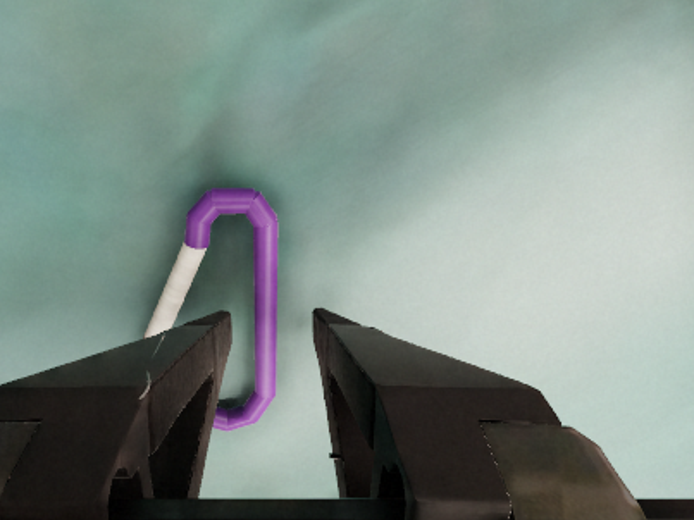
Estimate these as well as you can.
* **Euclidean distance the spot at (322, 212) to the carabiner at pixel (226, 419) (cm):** 7.6
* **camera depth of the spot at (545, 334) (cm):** 17.4
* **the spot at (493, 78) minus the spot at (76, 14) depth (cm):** 2.5
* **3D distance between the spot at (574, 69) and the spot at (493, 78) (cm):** 2.1
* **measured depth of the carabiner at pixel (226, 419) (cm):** 16.0
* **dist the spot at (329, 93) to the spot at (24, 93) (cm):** 7.8
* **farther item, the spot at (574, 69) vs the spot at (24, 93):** spot at (574, 69)
